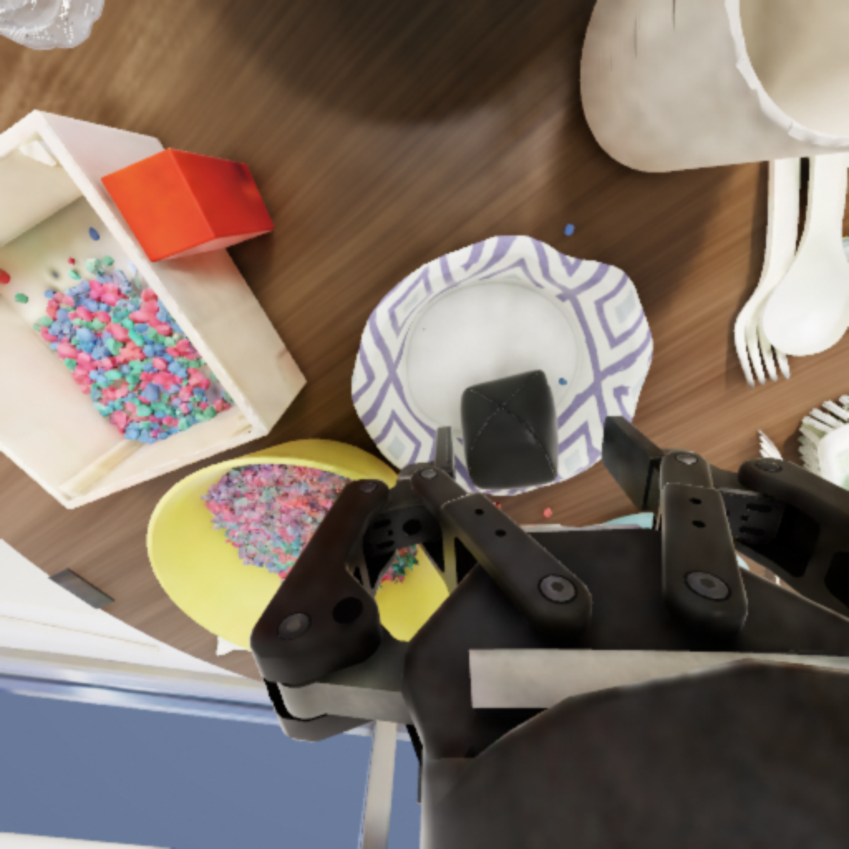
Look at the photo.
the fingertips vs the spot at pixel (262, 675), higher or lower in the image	Higher
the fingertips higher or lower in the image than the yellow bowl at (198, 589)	Higher
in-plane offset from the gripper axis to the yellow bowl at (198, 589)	0.192 m left, then 0.125 m down
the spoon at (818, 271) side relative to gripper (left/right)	Right
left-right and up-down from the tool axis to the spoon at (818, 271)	0.142 m right, then 0.067 m up
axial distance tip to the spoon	0.051 m
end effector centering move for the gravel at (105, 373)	0.231 m left, then 0.011 m up
